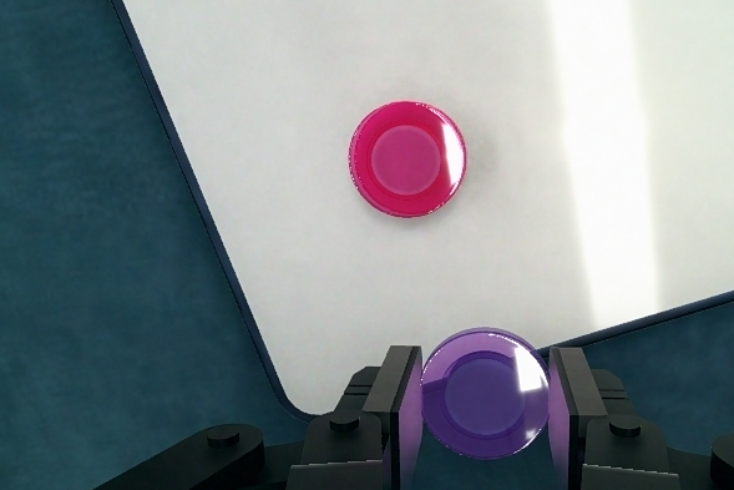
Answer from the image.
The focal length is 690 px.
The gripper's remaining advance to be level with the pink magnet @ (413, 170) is 3.4 cm.
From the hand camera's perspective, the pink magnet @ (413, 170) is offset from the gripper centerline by 4.7 cm up.
